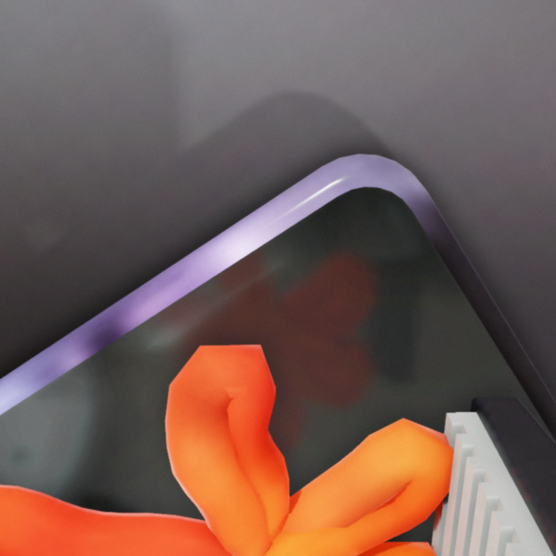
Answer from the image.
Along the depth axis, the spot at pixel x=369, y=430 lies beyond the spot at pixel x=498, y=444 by 3.8 centimetres.
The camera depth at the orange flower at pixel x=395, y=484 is 7.9 centimetres.
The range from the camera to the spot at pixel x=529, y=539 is 6.2 centimetres.
